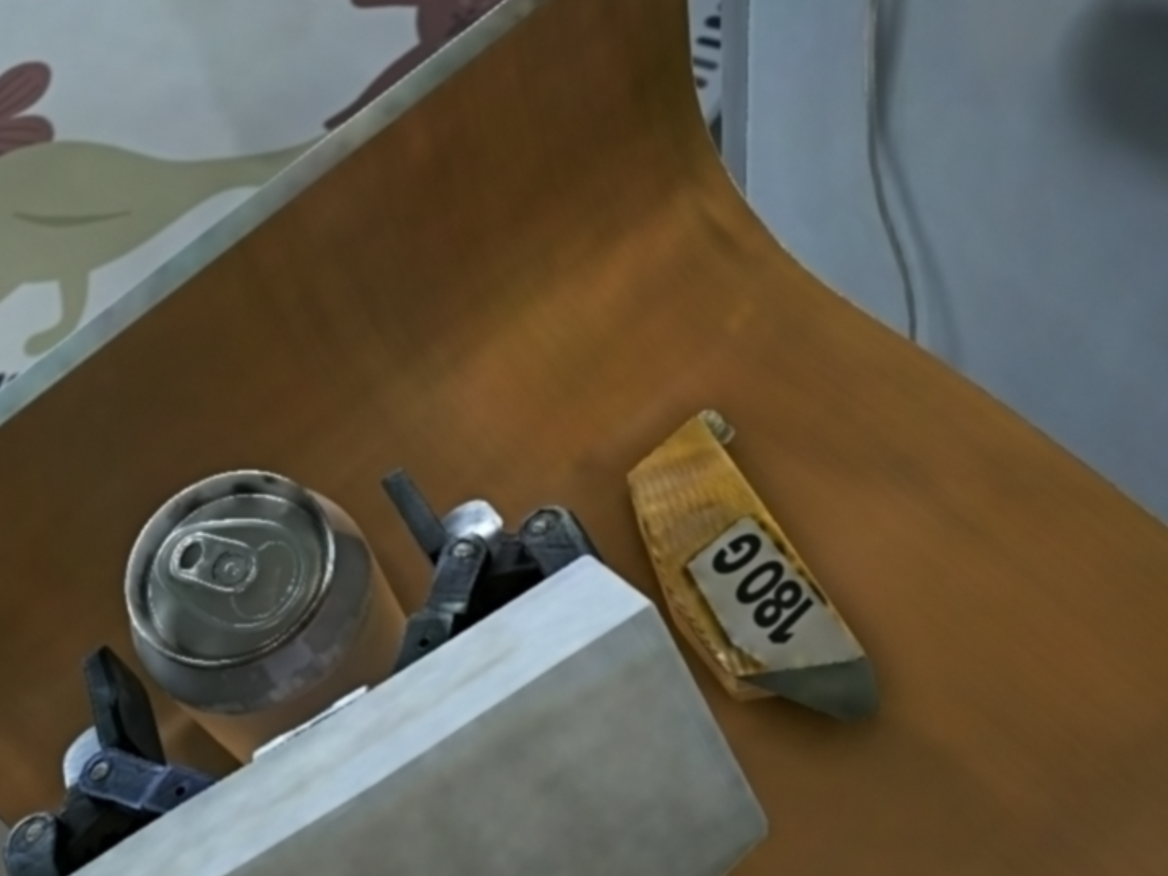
The yellow cheese package at (722, 541) has a width of 4.4 centimetres.
The estimated length of the yellow cheese package at (722, 541) is 9.3 centimetres.
The camera sees the yellow cheese package at (722, 541) at a depth of 36.2 centimetres.
